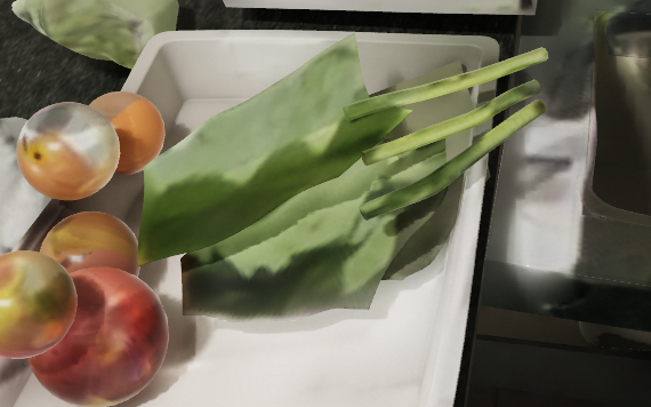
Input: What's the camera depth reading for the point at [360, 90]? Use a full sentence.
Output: The estimated depth of the point at [360, 90] from the camera is 835 mm.
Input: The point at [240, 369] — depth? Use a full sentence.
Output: Looking through the camera, the point at [240, 369] is about 781 mm away.
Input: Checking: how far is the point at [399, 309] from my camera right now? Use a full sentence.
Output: Judging by eye, the point at [399, 309] is 813 mm from the camera.
